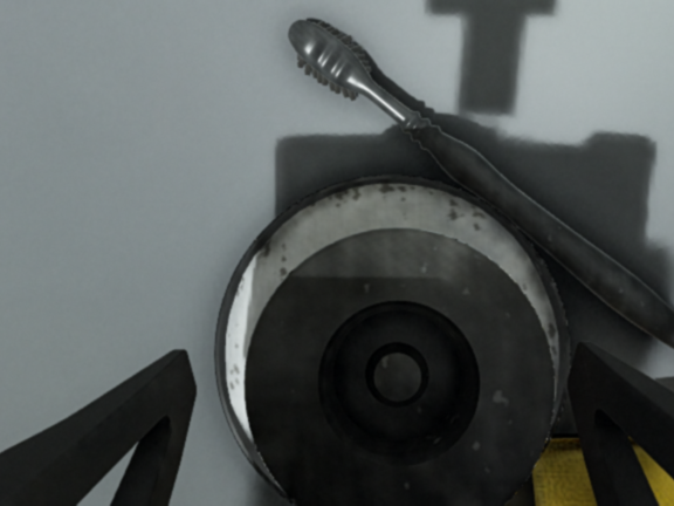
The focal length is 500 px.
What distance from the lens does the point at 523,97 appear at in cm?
18.9

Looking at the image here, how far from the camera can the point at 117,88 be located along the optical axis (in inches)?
7.28

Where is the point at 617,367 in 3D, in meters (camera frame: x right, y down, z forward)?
(0.054, 0.022, 0.093)

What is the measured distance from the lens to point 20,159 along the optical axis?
17.9 centimetres

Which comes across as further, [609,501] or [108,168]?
[108,168]

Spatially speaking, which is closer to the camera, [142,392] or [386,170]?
[142,392]

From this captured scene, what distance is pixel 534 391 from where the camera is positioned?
9.5 cm

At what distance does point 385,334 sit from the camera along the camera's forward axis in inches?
4.31

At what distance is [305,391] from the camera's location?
99 mm

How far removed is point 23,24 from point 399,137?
134 millimetres

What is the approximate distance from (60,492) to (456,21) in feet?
0.61

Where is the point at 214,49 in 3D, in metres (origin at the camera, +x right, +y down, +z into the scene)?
(-0.045, -0.076, 0.188)

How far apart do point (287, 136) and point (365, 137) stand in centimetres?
3.2

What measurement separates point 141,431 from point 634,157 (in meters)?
0.18

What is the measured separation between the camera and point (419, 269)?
99 mm

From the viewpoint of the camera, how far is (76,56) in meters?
0.18

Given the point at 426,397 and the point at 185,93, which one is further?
the point at 185,93
